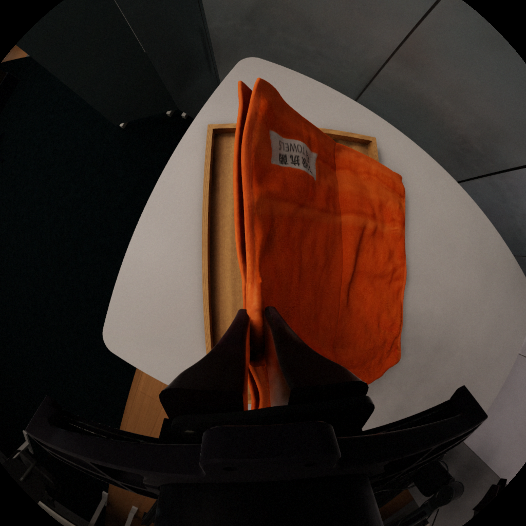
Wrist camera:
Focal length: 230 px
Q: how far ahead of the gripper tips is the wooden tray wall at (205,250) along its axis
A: Approx. 18cm.
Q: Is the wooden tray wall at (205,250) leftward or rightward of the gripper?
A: left
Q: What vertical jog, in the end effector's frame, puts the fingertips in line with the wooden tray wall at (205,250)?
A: Down by 2cm.
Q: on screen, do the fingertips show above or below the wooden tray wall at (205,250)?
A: Below.
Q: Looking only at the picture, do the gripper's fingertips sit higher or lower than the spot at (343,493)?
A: Higher.
